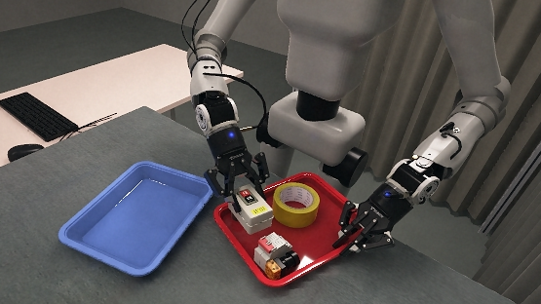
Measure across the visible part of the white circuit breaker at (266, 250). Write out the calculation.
Real size ≈ 7.9 cm
Edge pixels: (254, 260), (283, 238)
Apparent size = √((283 − 254)² + (260 − 238)²) = 36 px
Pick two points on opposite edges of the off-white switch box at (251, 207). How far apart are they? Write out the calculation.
Real size ≈ 6.9 cm
Edge pixels: (237, 219), (263, 199)
Apparent size = √((263 − 237)² + (219 − 199)²) = 33 px
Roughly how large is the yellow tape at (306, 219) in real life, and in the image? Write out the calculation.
Real size ≈ 10.5 cm
Edge pixels: (273, 200), (317, 210)
Apparent size = √((317 − 273)² + (210 − 200)²) = 45 px
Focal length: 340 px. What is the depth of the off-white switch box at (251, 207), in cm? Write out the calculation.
Distance = focal length × real size / apparent size = 340 × 6.9 / 33 = 71.1 cm
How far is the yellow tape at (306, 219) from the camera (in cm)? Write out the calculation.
Distance = focal length × real size / apparent size = 340 × 10.5 / 45 = 79.3 cm
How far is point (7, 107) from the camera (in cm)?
137.5
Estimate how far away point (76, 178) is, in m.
0.94
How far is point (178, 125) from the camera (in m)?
1.17
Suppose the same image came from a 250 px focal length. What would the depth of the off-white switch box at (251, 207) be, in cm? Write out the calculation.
Distance = focal length × real size / apparent size = 250 × 6.9 / 33 = 52.3 cm
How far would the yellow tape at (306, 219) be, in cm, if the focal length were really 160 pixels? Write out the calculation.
Distance = focal length × real size / apparent size = 160 × 10.5 / 45 = 37.3 cm
